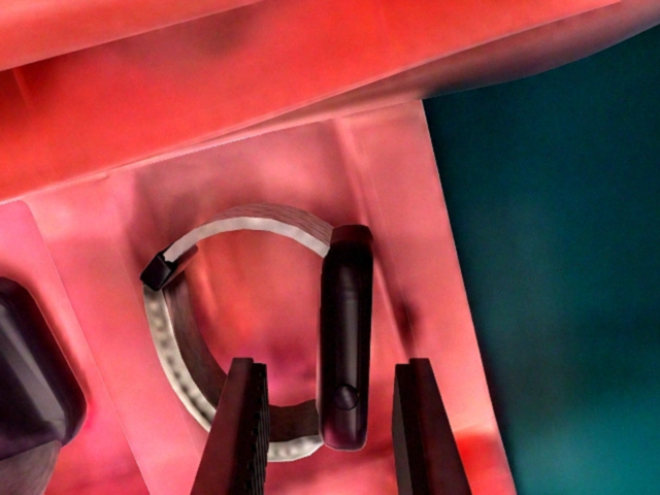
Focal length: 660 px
Q1. Is point <87, 151> farther from the camera than point <443, 370>? Return a boolean.
A1. False

Q2. Is point <51, 422> farther from the camera than point <8, 137>? Return a boolean.
A2. True

Q3. what is distance of point <551, 484> to the camera
Use metres. Tell me briefly.
A3. About 0.230 m.

Q4. What depth does the camera see point <653, 35> at? Use metres. Tell me briefly.
A4. Somewhere near 0.190 m.

Q5. Depth of point <267, 110> from the viewer? Use metres. Tell me briefly.
A5. It's about 0.092 m away.

